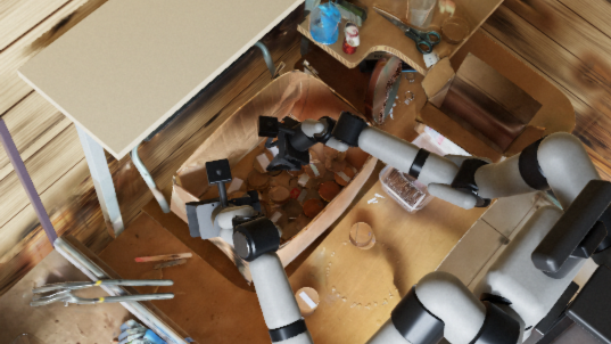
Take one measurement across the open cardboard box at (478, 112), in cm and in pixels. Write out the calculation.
Physical span: about 19.8 cm
Opposite edges: (454, 150), (503, 75)
Span in the image = sqrt((503 - 454)^2 + (150 - 75)^2) = 90 px
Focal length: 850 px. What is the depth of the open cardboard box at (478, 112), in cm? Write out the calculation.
Depth = focal length * physical span / span in the image = 850 * 19.8 / 90 = 187.0 cm
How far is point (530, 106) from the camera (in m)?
1.87
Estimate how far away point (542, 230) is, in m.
1.38
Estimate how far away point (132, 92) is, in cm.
127.1
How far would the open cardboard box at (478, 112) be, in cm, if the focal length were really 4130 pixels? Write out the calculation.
Depth = focal length * physical span / span in the image = 4130 * 19.8 / 90 = 908.6 cm
